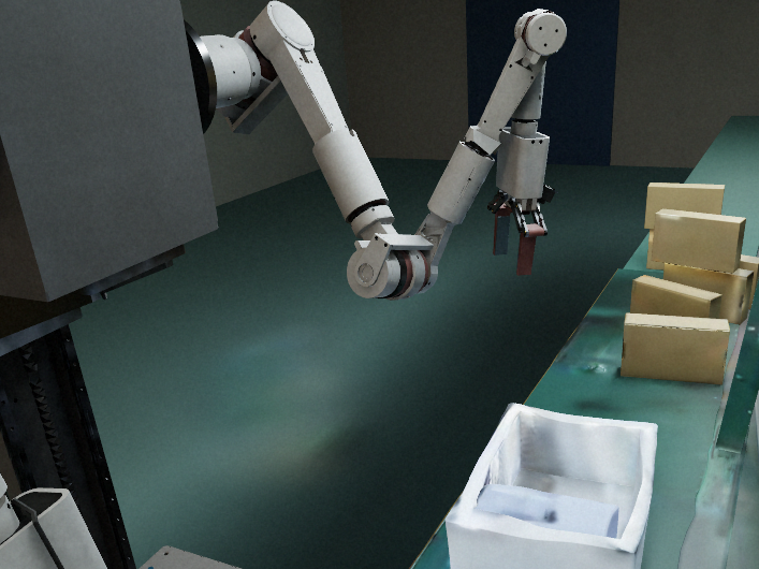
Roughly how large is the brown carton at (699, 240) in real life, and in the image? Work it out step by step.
Real size ≈ 17.7 cm
Edges: (654, 236), (742, 245)
Size in pixels = √((742 − 654)² + (245 − 236)²) = 88 px
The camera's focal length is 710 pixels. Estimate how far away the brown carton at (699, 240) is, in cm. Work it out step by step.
Depth = focal length × real size / size in pixels = 710 × 17.7 / 88 = 142.8 cm
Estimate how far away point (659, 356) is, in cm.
128.8
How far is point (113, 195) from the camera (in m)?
0.758
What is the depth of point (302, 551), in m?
2.061
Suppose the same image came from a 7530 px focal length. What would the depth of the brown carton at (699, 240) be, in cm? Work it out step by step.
Depth = focal length × real size / size in pixels = 7530 × 17.7 / 88 = 1514.6 cm
